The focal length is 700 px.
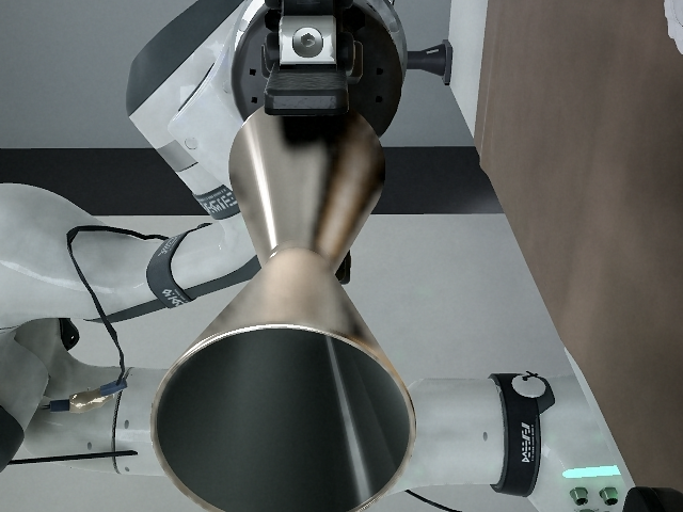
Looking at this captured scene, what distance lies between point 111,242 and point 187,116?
22.1 cm

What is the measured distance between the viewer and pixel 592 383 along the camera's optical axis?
0.563 m

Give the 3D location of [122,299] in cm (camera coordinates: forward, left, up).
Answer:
(52.5, 16.5, -3.3)

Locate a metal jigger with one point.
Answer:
[323,438]

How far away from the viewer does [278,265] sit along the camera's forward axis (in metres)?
0.130

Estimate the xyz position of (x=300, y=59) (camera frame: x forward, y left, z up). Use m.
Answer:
(0.200, 0.012, 0.057)

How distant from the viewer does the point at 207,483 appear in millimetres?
112

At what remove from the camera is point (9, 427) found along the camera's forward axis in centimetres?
61.1

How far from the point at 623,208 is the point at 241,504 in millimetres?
452

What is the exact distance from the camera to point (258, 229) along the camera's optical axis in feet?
0.520

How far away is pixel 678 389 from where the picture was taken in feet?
1.387

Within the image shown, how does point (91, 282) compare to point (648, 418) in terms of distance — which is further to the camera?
point (91, 282)

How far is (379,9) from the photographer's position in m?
0.339

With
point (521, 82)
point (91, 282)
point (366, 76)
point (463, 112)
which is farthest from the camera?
point (463, 112)

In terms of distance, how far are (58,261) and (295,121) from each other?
38.9 centimetres

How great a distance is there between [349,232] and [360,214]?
0.039ft

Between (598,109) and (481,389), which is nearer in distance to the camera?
(598,109)

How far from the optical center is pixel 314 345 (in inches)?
5.51
